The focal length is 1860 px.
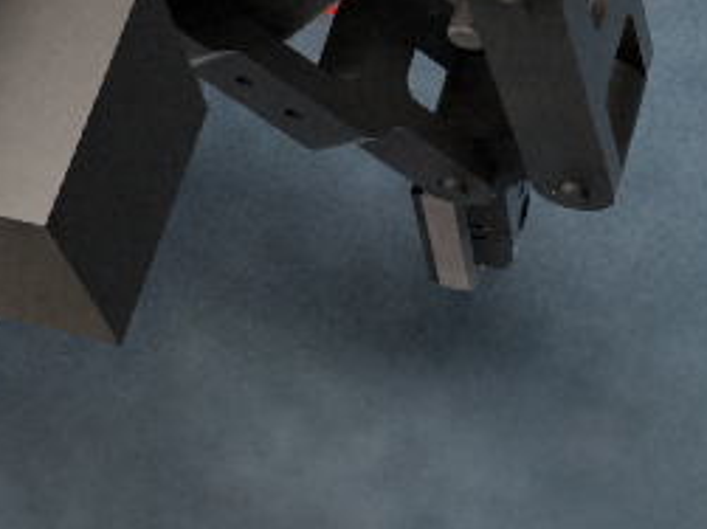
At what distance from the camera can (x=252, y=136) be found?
41.0 cm

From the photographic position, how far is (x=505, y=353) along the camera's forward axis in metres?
0.371

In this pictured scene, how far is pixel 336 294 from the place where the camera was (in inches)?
15.22

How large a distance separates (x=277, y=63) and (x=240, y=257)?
15.3 cm

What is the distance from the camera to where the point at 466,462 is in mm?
363

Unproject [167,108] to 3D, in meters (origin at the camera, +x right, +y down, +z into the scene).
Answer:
(-0.017, -0.014, 0.165)

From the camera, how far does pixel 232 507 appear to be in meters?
0.370

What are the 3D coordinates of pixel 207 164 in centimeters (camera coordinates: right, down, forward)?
(-3.2, -2.2, 41.0)

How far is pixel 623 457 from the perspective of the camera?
0.355 m

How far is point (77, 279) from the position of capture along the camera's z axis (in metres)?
0.154

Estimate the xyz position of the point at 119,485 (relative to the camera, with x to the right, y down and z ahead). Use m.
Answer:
(-0.048, 0.045, 0.378)

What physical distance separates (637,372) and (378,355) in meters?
0.052

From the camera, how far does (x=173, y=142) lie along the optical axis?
0.168 m

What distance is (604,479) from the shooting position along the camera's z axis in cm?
35.4
